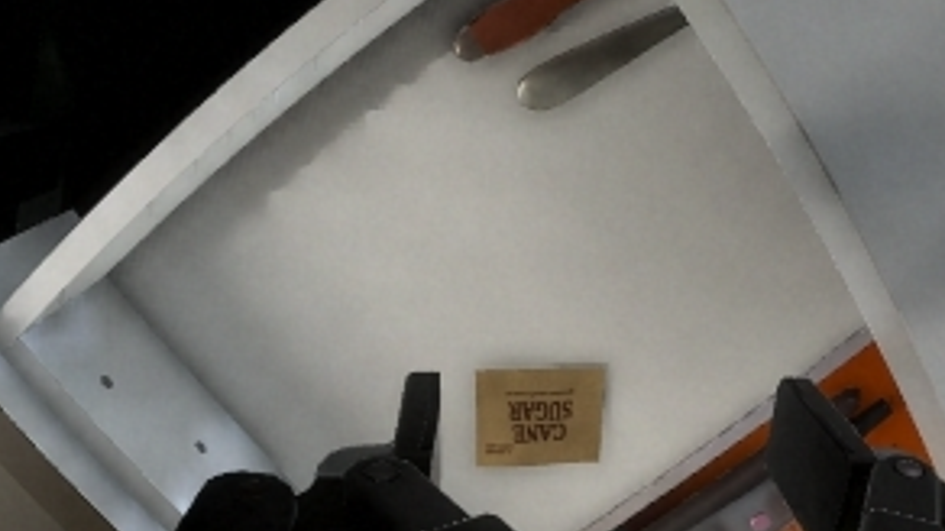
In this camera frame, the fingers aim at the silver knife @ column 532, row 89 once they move up.
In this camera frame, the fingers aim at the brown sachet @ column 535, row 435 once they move down.
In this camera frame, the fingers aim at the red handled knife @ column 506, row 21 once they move up.
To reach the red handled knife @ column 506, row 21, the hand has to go left.
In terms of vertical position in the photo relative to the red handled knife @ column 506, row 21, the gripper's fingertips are further down.
